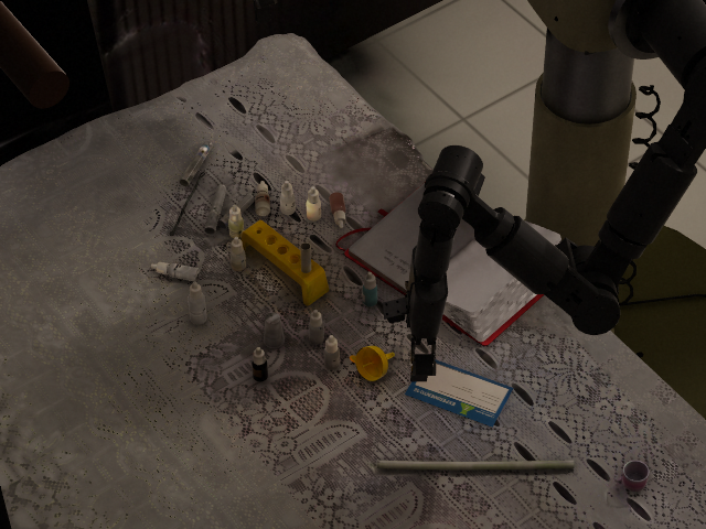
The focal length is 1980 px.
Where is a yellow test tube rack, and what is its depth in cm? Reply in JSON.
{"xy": [261, 237], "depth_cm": 309.1}
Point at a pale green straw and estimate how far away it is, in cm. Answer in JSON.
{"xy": [412, 463], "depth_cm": 284.9}
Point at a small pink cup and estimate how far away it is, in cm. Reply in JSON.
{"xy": [633, 470], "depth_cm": 283.8}
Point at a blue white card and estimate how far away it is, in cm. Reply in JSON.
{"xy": [481, 391], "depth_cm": 294.6}
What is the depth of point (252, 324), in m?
3.040
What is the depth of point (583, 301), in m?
2.653
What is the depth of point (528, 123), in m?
4.391
